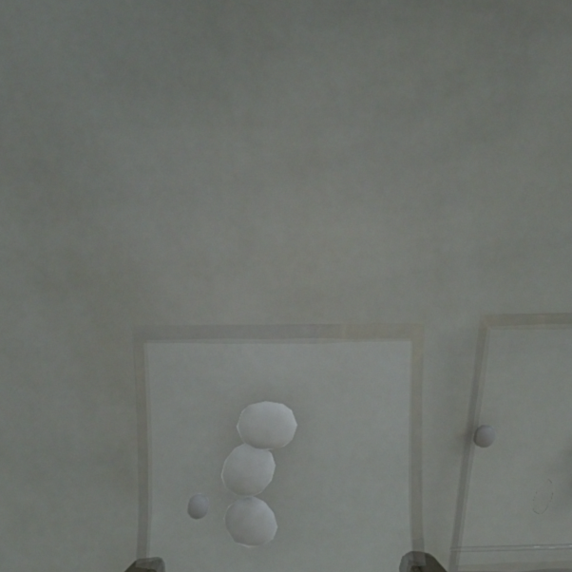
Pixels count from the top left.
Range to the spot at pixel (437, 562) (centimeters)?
about 8.5 centimeters

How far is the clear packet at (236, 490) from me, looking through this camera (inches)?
about 3.1 inches

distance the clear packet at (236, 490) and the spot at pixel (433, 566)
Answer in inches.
about 1.4 inches

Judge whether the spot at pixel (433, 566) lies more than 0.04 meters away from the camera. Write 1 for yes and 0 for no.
1

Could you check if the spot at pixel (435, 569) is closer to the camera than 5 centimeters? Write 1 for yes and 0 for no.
0

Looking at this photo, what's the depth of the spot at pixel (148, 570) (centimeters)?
about 8.4 centimeters

